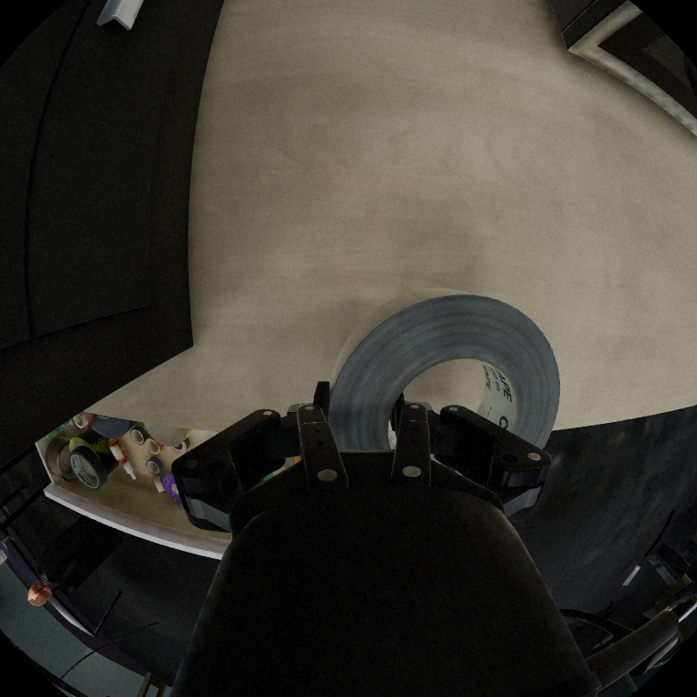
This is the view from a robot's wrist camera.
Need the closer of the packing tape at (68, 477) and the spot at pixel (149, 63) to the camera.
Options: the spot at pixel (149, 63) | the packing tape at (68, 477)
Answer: the spot at pixel (149, 63)
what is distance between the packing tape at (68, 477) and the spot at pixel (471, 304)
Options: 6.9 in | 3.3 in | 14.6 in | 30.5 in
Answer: 30.5 in
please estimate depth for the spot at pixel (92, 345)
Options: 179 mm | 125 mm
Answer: 125 mm
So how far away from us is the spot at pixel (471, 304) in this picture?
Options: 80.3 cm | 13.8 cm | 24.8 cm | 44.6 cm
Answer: 13.8 cm
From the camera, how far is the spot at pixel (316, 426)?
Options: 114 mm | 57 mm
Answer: 114 mm
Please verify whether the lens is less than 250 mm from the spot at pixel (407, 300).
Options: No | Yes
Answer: Yes
